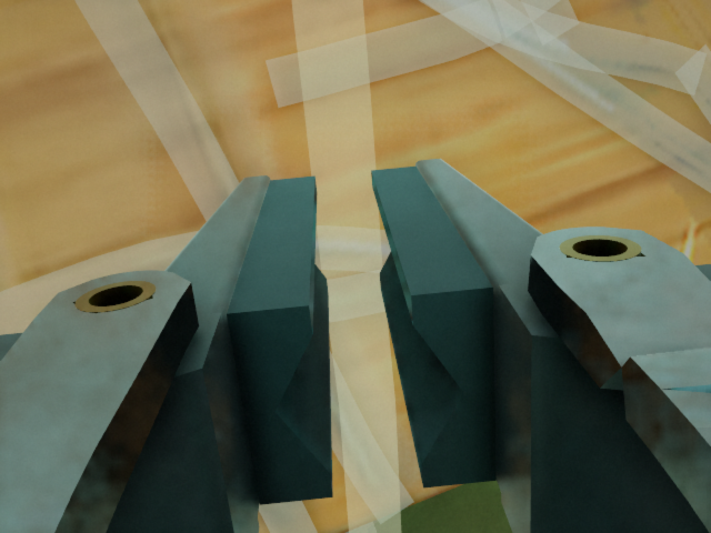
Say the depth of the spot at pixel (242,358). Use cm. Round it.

Close to 6 centimeters.

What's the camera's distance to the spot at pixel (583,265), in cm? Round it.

The depth is 5 centimeters.

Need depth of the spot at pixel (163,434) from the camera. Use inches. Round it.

Approximately 2 inches.

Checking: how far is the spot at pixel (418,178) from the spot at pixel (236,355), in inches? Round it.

Close to 2 inches.

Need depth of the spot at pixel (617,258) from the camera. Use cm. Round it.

Depth: 5 centimeters.

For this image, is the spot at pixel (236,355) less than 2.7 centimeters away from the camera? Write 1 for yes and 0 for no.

0

